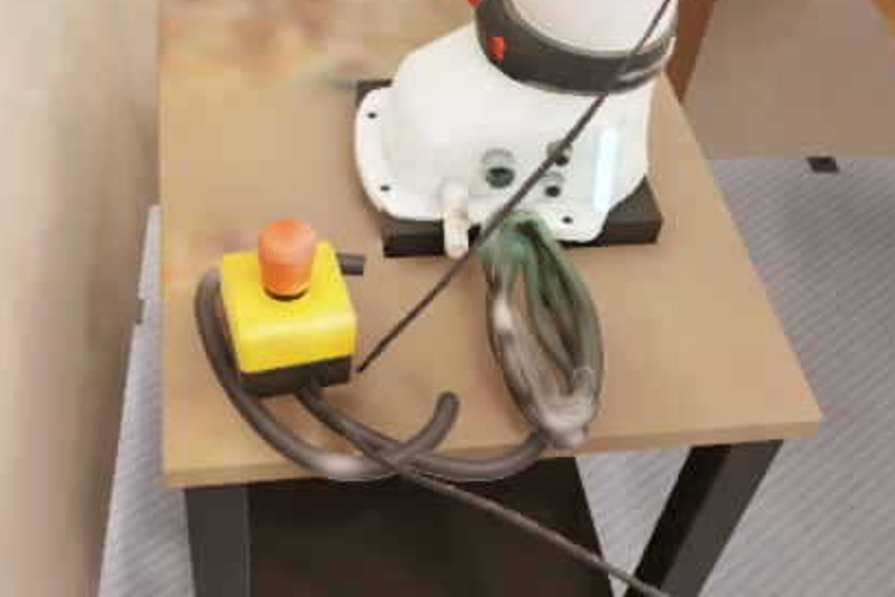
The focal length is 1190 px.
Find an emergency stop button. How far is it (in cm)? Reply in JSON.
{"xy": [296, 281], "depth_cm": 71.8}
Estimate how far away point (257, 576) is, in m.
1.097
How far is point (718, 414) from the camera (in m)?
0.781
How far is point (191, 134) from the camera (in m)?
0.926
